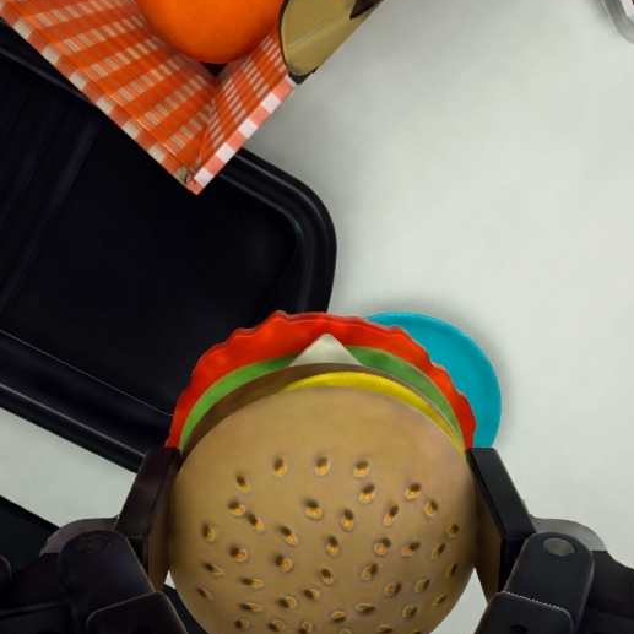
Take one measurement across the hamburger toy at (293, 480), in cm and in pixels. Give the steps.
True span ≈ 6.1 cm
Edges: (175, 480), (473, 480)
Span in pixels = 473 − 175 = 298 px
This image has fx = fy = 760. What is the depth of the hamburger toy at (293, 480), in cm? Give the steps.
Distance = focal length × true span / span in pixels = 760 × 6.1 / 298 = 15.6 cm
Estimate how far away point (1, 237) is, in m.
0.345
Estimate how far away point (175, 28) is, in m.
0.278
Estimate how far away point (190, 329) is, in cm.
35.8
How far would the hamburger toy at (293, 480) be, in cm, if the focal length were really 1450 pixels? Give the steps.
Distance = focal length × true span / span in pixels = 1450 × 6.1 / 298 = 29.7 cm
